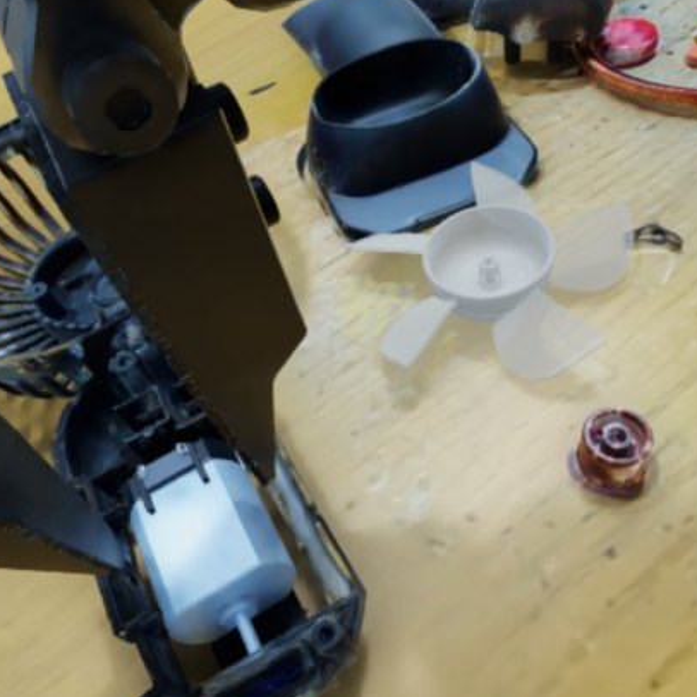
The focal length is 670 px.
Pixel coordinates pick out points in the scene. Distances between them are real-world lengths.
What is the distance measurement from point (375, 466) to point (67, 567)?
55 mm

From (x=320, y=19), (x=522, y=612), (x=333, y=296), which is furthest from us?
(x=320, y=19)

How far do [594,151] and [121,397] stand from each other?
0.12m

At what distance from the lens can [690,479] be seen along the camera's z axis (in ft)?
0.35

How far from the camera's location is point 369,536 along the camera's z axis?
4.44 inches

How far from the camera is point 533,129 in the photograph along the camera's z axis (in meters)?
0.17

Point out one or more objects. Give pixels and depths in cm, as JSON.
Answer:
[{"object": "black fan stand", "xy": [418, 124], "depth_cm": 15.3}, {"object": "red round disc", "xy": [627, 43], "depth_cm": 17.4}, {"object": "small silver motor", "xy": [184, 543], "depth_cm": 9.9}, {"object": "red trim ring", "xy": [620, 79], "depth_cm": 16.5}]

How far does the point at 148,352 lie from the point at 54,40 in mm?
90

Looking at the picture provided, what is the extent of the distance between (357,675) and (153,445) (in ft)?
0.16

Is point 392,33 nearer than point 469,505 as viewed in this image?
No

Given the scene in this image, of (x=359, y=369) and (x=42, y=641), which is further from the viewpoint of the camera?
(x=359, y=369)

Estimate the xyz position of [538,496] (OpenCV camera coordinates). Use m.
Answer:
(0.032, 0.025, 0.111)

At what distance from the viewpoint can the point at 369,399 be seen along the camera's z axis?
129 millimetres

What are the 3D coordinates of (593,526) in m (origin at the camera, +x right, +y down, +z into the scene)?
(0.039, 0.028, 0.106)

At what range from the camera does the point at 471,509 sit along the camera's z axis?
112 millimetres

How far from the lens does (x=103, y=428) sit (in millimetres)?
128

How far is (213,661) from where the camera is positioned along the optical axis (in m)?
0.11

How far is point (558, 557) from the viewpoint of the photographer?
0.10 metres
